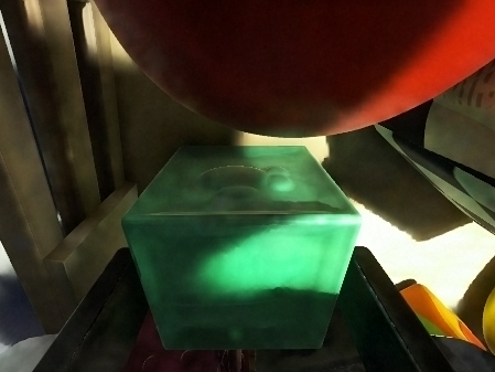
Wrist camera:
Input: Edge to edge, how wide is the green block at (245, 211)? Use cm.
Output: ~5.3 cm
